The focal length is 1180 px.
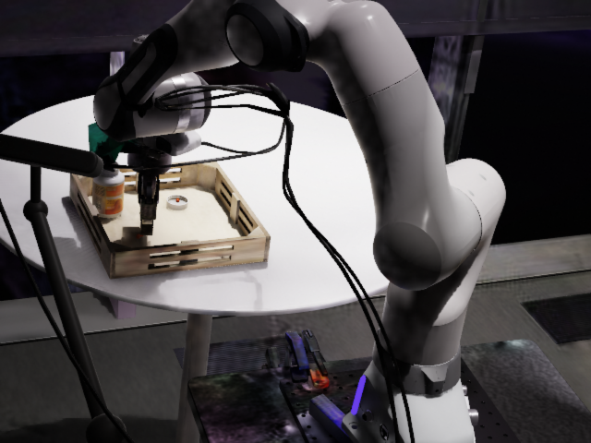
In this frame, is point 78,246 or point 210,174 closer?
point 78,246

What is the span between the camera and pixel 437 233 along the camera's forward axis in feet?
4.64

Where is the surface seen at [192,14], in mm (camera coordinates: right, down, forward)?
(-142, -286, 1623)

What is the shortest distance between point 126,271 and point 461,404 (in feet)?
2.06

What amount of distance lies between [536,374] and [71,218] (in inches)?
33.47

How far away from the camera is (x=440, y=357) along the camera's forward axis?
157.1 cm

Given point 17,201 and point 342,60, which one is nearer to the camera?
point 342,60

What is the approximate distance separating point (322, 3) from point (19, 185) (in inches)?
35.86

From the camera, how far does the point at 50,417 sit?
322.4 centimetres

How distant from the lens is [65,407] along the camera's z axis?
10.718ft

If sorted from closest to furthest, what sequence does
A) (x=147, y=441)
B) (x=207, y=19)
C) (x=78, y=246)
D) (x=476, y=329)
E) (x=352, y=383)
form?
(x=207, y=19) < (x=352, y=383) < (x=78, y=246) < (x=147, y=441) < (x=476, y=329)

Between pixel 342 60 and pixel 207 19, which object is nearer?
pixel 342 60

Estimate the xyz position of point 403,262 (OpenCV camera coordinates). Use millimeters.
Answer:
(130, 49, 1416)

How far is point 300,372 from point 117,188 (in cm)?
51.6

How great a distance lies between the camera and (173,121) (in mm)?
1814

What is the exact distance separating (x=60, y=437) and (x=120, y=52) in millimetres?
1061

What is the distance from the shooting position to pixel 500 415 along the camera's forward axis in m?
1.76

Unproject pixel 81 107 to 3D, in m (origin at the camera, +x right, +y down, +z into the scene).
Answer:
(-0.456, -0.243, 2.509)

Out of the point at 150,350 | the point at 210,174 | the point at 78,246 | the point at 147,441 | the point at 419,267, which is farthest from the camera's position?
the point at 150,350

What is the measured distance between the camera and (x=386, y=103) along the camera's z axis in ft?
4.70

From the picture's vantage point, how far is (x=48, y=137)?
7.754 ft

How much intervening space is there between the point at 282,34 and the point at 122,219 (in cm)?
75.9

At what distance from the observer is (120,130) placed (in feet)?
5.84
